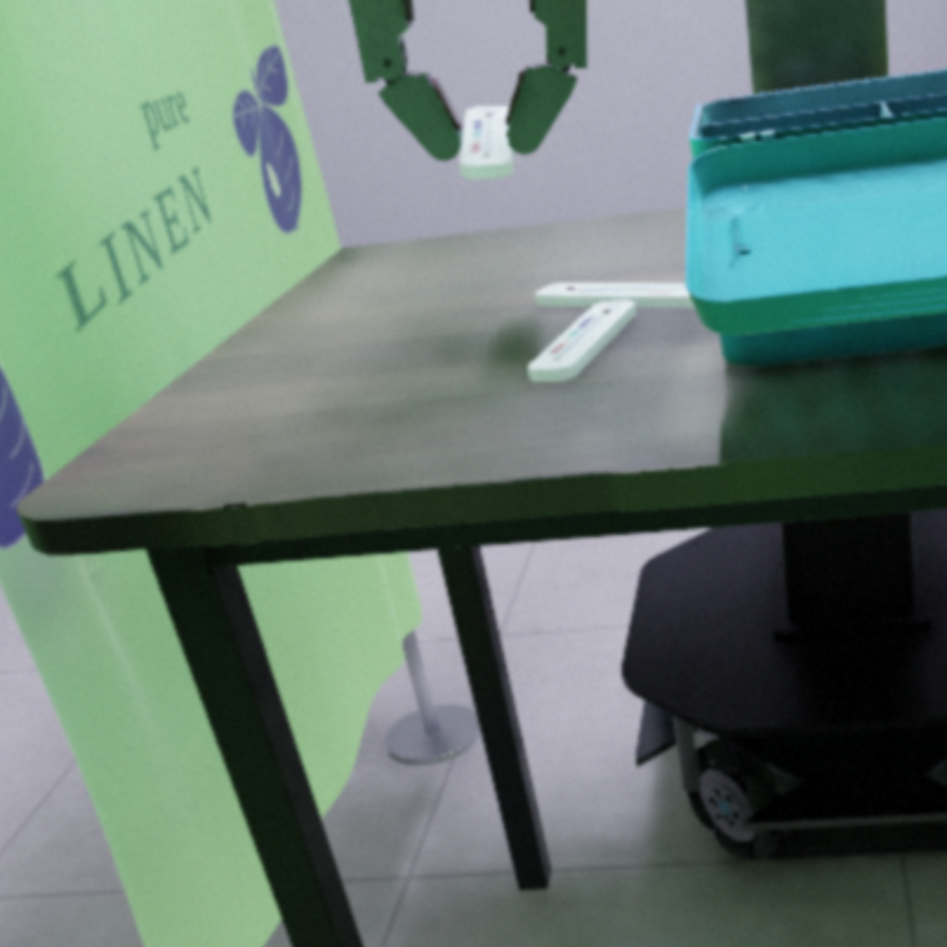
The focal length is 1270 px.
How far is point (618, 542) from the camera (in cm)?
233.2
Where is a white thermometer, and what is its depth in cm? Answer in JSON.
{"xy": [578, 349], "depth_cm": 80.1}
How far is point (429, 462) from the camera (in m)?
0.685
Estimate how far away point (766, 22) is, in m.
1.138
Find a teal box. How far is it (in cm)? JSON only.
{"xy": [853, 272], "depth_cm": 60.5}
